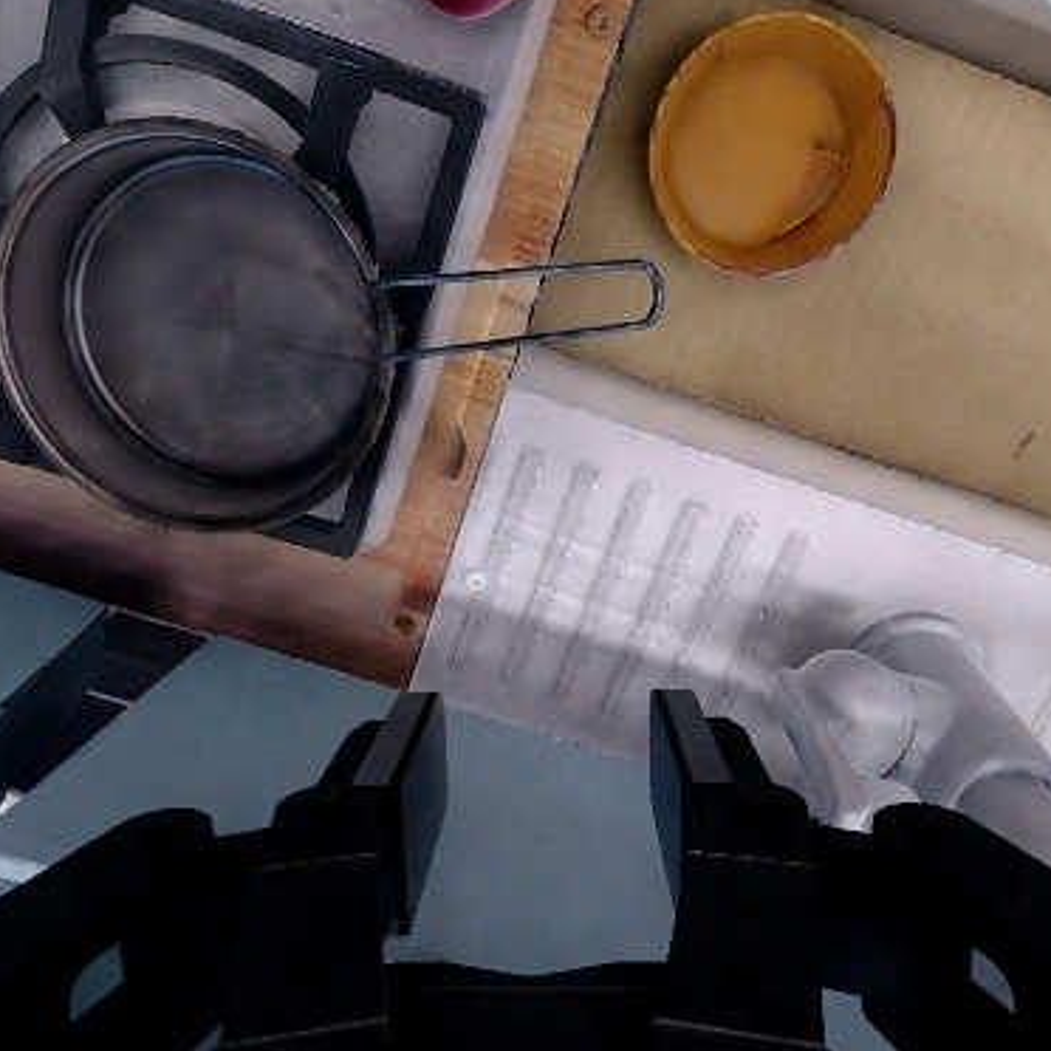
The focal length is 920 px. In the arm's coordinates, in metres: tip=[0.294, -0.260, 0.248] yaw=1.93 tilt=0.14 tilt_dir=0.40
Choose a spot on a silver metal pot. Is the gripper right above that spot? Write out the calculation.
Silver metal pot: at (182, 408)
Where the gripper would land: (551, 490)
Offset right in the picture ≈ -0.101 m
Offset up in the picture ≈ 0.036 m
Picture right, in the arm's axes = (cos(yaw), sin(yaw)) = (cos(1.93), sin(1.93)) = (-0.352, 0.936)
Picture up, in the arm's axes = (-sin(yaw), cos(yaw)) = (-0.936, -0.352)
Move = offset right * picture right + offset up * picture up = -0.101 * (-0.352, 0.936) + 0.036 * (-0.936, -0.352) = (0.002, -0.107) m
Goal = tip + move = (0.294, -0.260) + (0.002, -0.107) = (0.296, -0.367) m
Distance to move = sqrt(0.002^2 + (-0.107)^2) = 0.107 m
Lined up (within 0.02 m)? 0.107 >= 0.02, so no
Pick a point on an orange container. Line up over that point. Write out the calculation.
Orange container: at (775, 94)
Where the gripper would land: (551, 490)
Offset right in the picture ≈ 0.083 m
Offset up in the picture ≈ 0.119 m
Picture right, in the arm's axes = (cos(yaw), sin(yaw)) = (cos(1.93), sin(1.93)) = (-0.352, 0.936)
Picture up, in the arm's axes = (-sin(yaw), cos(yaw)) = (-0.936, -0.352)
Move = offset right * picture right + offset up * picture up = 0.083 * (-0.352, 0.936) + 0.119 * (-0.936, -0.352) = (-0.141, 0.036) m
Goal = tip + move = (0.294, -0.260) + (-0.141, 0.036) = (0.153, -0.224) m
Distance to move = sqrt((-0.141)^2 + 0.036^2) = 0.146 m
Lined up before the move (within 0.02 m)? 0.146 >= 0.02, so no
